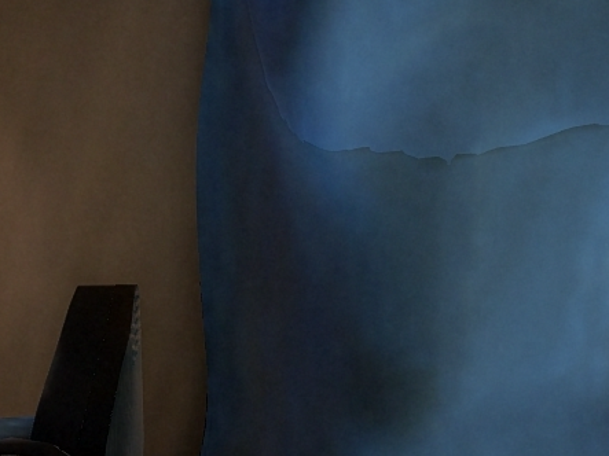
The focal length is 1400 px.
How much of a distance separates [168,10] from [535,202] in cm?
7.6

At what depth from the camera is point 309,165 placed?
0.14 metres

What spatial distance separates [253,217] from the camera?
0.19 m

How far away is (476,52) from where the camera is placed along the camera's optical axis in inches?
5.05

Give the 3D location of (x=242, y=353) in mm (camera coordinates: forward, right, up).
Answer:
(207, -9, -18)

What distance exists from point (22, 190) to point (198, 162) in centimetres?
2.7

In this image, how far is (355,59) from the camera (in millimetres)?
131

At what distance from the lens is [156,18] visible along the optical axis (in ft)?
0.63

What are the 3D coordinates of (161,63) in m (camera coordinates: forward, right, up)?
(0.194, -0.020, 0.023)

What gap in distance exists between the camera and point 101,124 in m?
0.20

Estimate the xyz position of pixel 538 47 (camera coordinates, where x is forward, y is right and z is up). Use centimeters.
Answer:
(12.7, 2.1, 1.6)

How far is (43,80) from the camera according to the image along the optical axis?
0.641 ft

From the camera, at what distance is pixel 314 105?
135 millimetres

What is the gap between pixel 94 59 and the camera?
0.636ft

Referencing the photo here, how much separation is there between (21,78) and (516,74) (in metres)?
0.09
